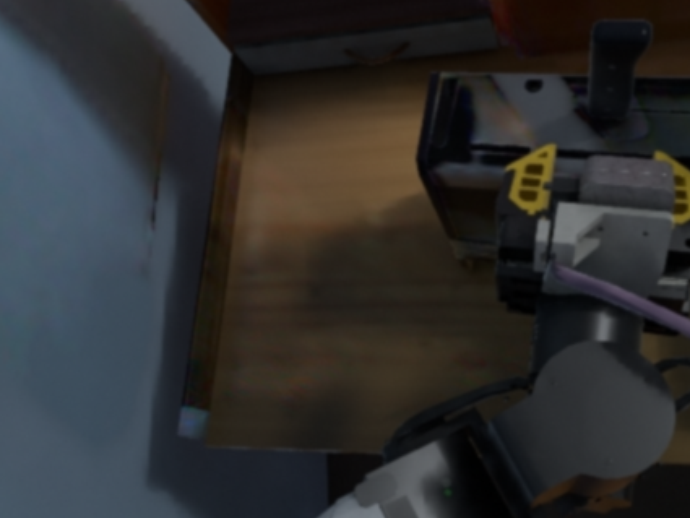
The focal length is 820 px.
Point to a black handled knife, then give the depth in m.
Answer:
(608, 39), 0.461 m

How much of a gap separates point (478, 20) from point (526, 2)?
51mm

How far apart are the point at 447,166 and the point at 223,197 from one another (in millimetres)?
331

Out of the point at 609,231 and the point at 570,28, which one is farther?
the point at 570,28

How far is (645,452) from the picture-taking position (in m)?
0.328

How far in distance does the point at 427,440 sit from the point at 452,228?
29.1 centimetres

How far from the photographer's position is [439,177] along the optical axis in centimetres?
60.2

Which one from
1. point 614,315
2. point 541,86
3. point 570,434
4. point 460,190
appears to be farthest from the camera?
point 460,190

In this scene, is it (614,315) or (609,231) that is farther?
(614,315)

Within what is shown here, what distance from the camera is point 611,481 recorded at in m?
0.334

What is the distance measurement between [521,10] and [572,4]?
0.047m

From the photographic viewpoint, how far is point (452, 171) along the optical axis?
0.585m

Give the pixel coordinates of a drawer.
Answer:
(450, 30)

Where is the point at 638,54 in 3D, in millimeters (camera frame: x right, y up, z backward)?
(168, 117, -467)

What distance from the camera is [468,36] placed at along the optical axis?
0.816m

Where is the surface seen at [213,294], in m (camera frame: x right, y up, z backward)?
(-0.131, -0.035, -0.824)

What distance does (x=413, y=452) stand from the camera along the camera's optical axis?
409 mm

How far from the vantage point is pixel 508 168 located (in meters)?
0.480

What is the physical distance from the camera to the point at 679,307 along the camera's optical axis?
43.1 cm
